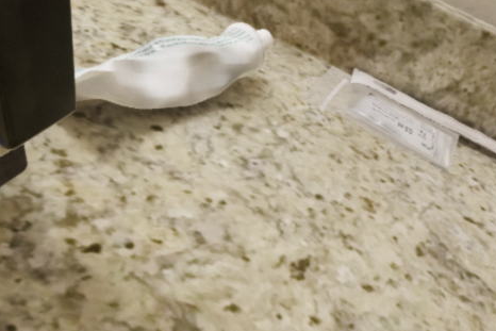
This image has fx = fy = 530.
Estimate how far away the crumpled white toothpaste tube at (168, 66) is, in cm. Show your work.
Actual span ≈ 3.9 cm
Opposite edges: (163, 37), (176, 106)
Span in pixels = √((176 − 163)² + (106 − 37)²) = 70 px
Distance = focal length × actual span ÷ span in pixels = 530 × 3.9 ÷ 70 = 29.5 cm
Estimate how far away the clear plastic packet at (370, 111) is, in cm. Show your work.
Actual span ≈ 11.8 cm
Opposite edges: (316, 82), (453, 157)
Span in pixels = √((453 − 316)² + (157 − 82)²) = 156 px
Distance = focal length × actual span ÷ span in pixels = 530 × 11.8 ÷ 156 = 40.1 cm
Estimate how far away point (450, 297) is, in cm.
27.6
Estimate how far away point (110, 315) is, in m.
0.19
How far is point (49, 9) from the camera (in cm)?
13.9
